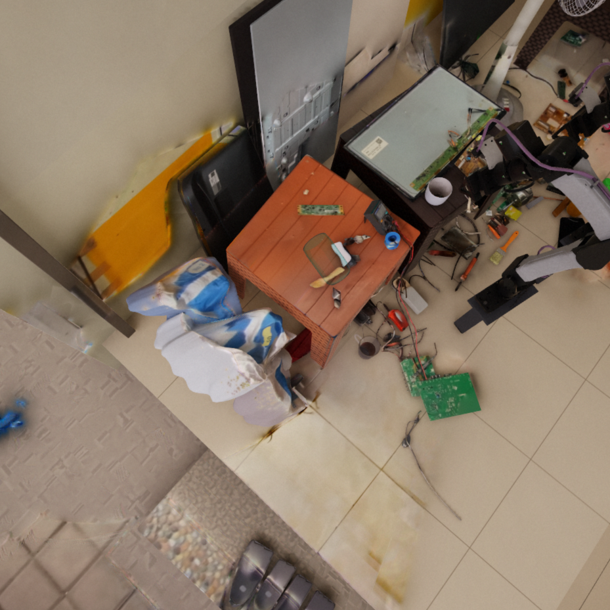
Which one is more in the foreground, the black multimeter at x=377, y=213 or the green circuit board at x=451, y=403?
The black multimeter.

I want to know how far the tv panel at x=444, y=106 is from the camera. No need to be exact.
Approximately 1.6m.

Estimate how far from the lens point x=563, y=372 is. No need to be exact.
Approximately 1.7m.

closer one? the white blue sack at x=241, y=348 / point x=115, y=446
The white blue sack at x=241, y=348.

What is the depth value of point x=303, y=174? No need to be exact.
Approximately 1.5m.

